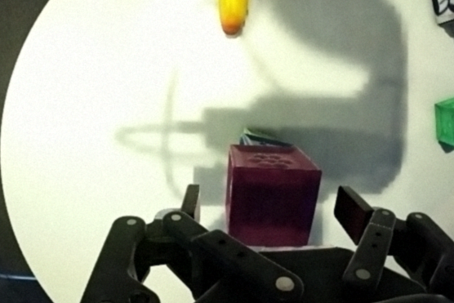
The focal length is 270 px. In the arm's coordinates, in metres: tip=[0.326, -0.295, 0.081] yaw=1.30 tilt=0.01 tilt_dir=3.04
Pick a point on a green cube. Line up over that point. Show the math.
Green cube: pixel (445, 122)
Spot straight below the gripper: (259, 173)
Gap right in the picture: about 0.288 m
Gap up in the picture: about 0.038 m
Picture right, in the arm's axes = (cos(yaw), sin(yaw)) = (cos(1.30), sin(1.30)) = (0.267, 0.964)
Picture up, in the arm's axes = (-sin(yaw), cos(yaw)) = (-0.964, 0.267)
Move = gap right * picture right + gap up * picture up = 0.288 * (0.267, 0.964) + 0.038 * (-0.964, 0.267) = (0.040, 0.288) m
New position = tip + move = (0.326, -0.295) + (0.040, 0.288) = (0.366, -0.007) m
Length of the move = sqrt(0.040^2 + 0.288^2) = 0.291 m
Lined up to begin with (within 0.02 m)? 0.291 >= 0.02, so no
